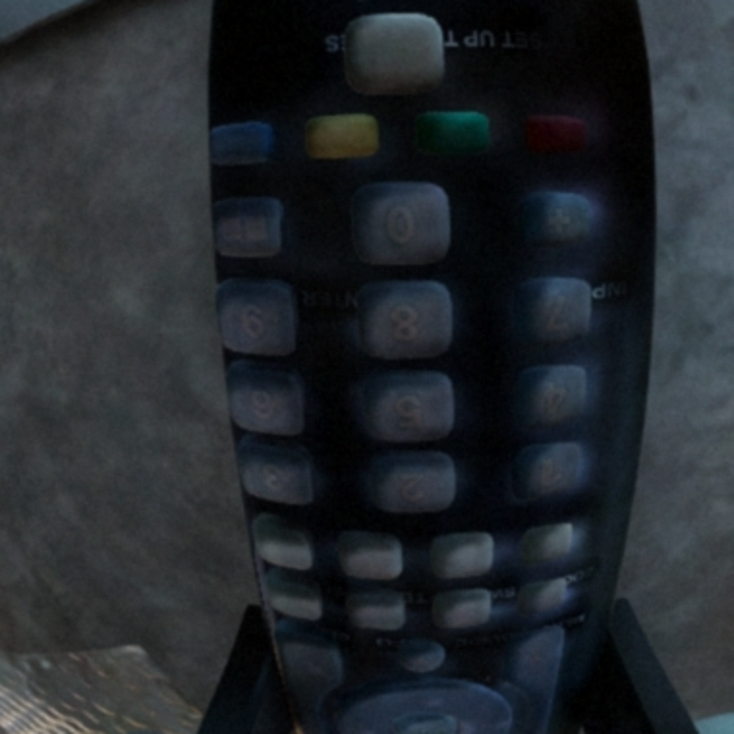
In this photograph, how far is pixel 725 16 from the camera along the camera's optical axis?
0.083 meters

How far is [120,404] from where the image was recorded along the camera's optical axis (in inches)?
4.83

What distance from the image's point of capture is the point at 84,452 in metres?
0.128

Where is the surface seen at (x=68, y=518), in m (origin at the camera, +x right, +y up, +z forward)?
(-0.081, -0.044, 0.136)

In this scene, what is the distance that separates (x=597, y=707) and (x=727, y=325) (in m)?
0.081

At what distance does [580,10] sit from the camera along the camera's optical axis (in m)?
0.039

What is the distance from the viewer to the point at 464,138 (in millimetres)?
41

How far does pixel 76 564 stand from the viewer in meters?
0.140

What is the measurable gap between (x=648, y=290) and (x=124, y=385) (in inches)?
4.34

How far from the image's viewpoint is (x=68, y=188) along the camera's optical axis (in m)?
0.110

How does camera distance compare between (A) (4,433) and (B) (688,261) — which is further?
(A) (4,433)

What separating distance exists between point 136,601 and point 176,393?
6.9 centimetres

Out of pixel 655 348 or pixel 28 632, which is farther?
pixel 28 632

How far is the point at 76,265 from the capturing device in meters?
0.114

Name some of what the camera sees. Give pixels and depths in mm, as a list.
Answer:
- black remote control (514, 259): 46 mm

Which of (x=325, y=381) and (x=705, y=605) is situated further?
(x=705, y=605)

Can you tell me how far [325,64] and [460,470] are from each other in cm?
3.9

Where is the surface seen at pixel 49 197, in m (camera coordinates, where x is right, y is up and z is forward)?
(-0.074, 0.035, 0.111)
